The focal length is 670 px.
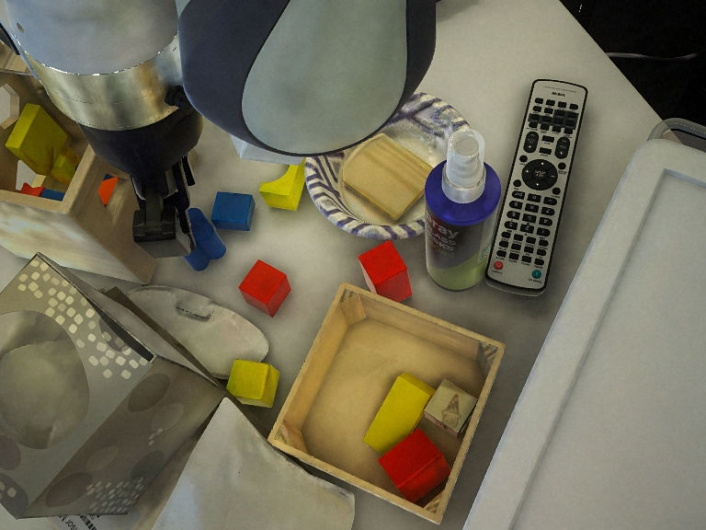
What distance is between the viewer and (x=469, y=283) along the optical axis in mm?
544

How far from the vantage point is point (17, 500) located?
362 millimetres

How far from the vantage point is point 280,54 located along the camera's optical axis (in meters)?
0.228

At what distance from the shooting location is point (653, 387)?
40.3cm

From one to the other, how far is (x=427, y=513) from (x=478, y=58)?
0.429 meters

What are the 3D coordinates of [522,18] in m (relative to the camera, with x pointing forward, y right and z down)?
(0.666, 0.169, -0.245)

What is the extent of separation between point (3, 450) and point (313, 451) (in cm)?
22.8

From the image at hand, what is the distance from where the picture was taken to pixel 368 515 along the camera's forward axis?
505 millimetres

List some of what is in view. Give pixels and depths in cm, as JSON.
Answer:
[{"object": "red block", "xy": [416, 466], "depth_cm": 47.6}, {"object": "box", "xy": [88, 372], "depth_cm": 38.2}, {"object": "yellow block", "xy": [32, 135], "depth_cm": 57.3}, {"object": "remote control", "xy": [537, 222], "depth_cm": 55.6}]

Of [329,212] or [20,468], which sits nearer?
[20,468]

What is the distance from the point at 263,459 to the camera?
466 mm

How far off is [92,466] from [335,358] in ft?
0.699

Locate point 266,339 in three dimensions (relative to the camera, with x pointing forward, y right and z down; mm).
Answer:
(565, -73, 63)

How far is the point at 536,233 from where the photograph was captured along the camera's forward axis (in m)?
0.552

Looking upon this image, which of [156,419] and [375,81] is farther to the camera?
[156,419]

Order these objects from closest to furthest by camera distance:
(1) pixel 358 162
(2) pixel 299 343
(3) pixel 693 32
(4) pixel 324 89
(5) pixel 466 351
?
(4) pixel 324 89
(5) pixel 466 351
(2) pixel 299 343
(1) pixel 358 162
(3) pixel 693 32

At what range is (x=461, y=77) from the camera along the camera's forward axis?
64.8 centimetres

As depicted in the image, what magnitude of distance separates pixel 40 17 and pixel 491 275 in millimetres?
372
